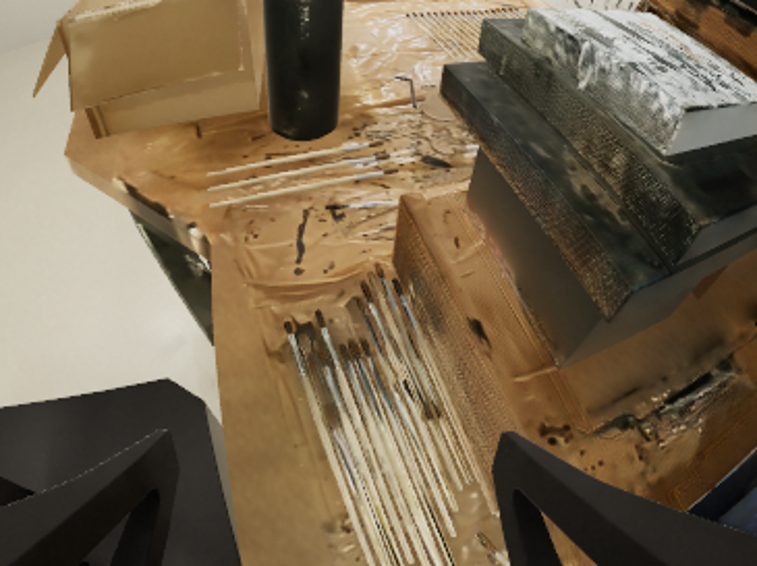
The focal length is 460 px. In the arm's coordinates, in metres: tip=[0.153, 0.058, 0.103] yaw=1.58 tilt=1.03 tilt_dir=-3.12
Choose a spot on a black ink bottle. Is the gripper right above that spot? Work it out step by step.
Black ink bottle: at (314, 15)
Going straight down, the gripper lands at: (337, 525)
Error right in the picture ≈ -0.012 m
Error up in the picture ≈ 0.201 m
Picture right, in the arm's axes = (cos(yaw), sin(yaw)) = (cos(1.58), sin(1.58)) = (-0.009, 1.000)
Picture up, in the arm's axes = (-sin(yaw), cos(yaw)) = (-1.000, -0.009)
Move = error right × picture right + error up × picture up = -0.012 × (-0.009, 1.000) + 0.201 × (-1.000, -0.009) = (-0.201, -0.014) m
Target = tip + move = (0.153, 0.058) + (-0.201, -0.014) = (-0.048, 0.044) m
Distance to move = √((-0.201)² + (-0.014)²) = 0.201 m
Lined up (within 0.02 m)? 0.201 ≥ 0.02, so no
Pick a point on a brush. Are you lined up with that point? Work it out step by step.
Brush: at (430, 546)
Going straight down, the gripper lands at: (337, 525)
Error right in the picture ≈ 0.052 m
Error up in the picture ≈ -0.016 m
Picture right, in the arm's axes = (cos(yaw), sin(yaw)) = (cos(1.58), sin(1.58)) = (-0.009, 1.000)
Picture up, in the arm's axes = (-sin(yaw), cos(yaw)) = (-1.000, -0.009)
Move = error right × picture right + error up × picture up = 0.052 × (-0.009, 1.000) + (-0.016) × (-1.000, -0.009) = (0.016, 0.052) m
Target = tip + move = (0.153, 0.058) + (0.016, 0.052) = (0.169, 0.110) m
Distance to move = √(0.016² + 0.052²) = 0.054 m
Lined up (within 0.02 m)? 0.054 ≥ 0.02, so no
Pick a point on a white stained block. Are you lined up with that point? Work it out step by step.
White stained block: at (629, 81)
Going straight down, the gripper lands at: (337, 525)
Error right in the picture ≈ 0.108 m
Error up in the picture ≈ 0.107 m
Picture right, in the arm's axes = (cos(yaw), sin(yaw)) = (cos(1.58), sin(1.58)) = (-0.009, 1.000)
Picture up, in the arm's axes = (-sin(yaw), cos(yaw)) = (-1.000, -0.009)
Move = error right × picture right + error up × picture up = 0.108 × (-0.009, 1.000) + 0.107 × (-1.000, -0.009) = (-0.108, 0.107) m
Target = tip + move = (0.153, 0.058) + (-0.108, 0.107) = (0.045, 0.165) m
Distance to move = √((-0.108)² + 0.107²) = 0.152 m
Lined up (within 0.02 m)? 0.152 ≥ 0.02, so no
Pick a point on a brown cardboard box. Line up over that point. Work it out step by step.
Brown cardboard box: at (154, 48)
Going straight down, the gripper lands at: (337, 525)
Error right in the picture ≈ -0.172 m
Error up in the picture ≈ 0.355 m
Picture right, in the arm's axes = (cos(yaw), sin(yaw)) = (cos(1.58), sin(1.58)) = (-0.009, 1.000)
Picture up, in the arm's axes = (-sin(yaw), cos(yaw)) = (-1.000, -0.009)
Move = error right × picture right + error up × picture up = -0.172 × (-0.009, 1.000) + 0.355 × (-1.000, -0.009) = (-0.353, -0.175) m
Target = tip + move = (0.153, 0.058) + (-0.353, -0.175) = (-0.200, -0.117) m
Distance to move = √((-0.353)² + (-0.175)²) = 0.394 m
Lined up before moving (within 0.02 m)? 0.394 ≥ 0.02, so no
